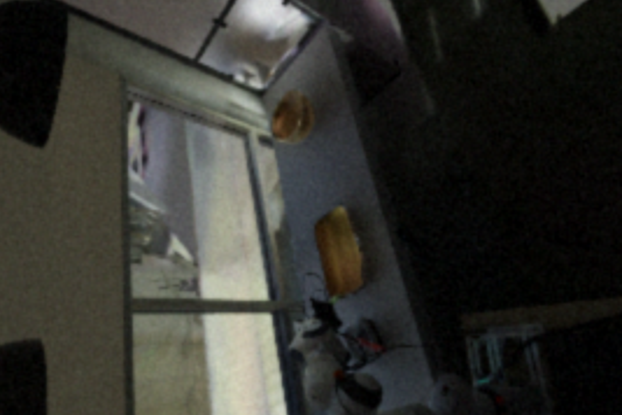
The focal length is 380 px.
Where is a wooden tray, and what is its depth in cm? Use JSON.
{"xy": [348, 271], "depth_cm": 187.4}
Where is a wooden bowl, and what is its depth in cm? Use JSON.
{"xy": [287, 124], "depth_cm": 232.1}
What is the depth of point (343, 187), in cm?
197.6
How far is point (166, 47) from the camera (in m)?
2.182
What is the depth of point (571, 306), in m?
1.247
